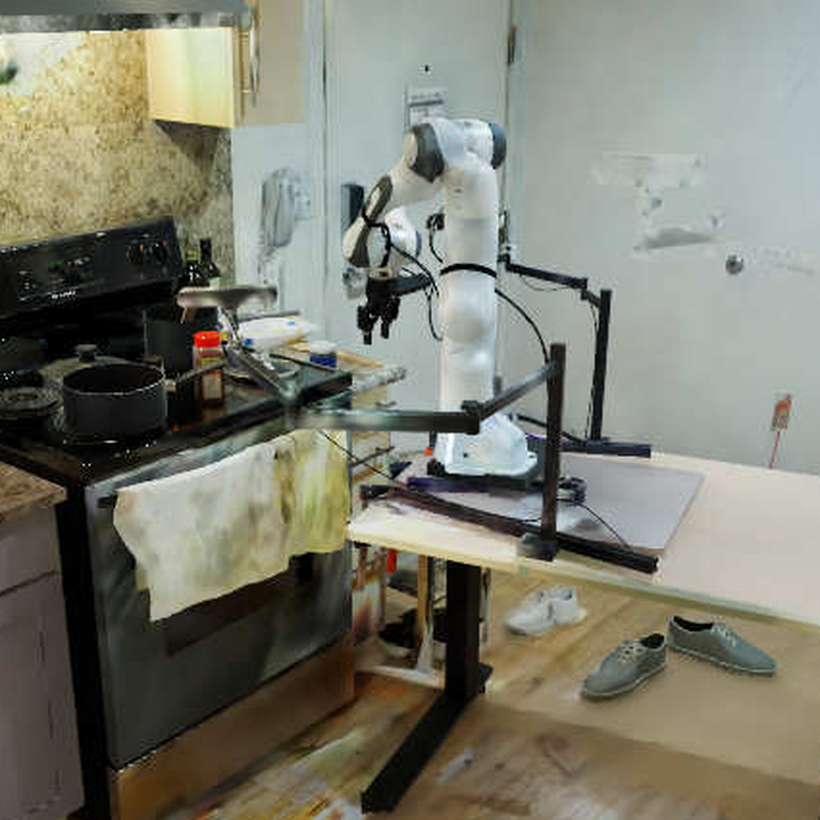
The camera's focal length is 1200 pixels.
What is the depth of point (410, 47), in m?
3.696
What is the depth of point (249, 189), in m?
3.332
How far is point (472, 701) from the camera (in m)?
3.035
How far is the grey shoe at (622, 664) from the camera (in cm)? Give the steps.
Actual size ≈ 12.1 cm
Edge pixels: (613, 650), (638, 689)
Size in pixels = √((638 − 613)² + (689 − 650)²) = 46 px
Distance = focal length × actual size ÷ size in pixels = 1200 × 12.1 ÷ 46 = 315.7 cm
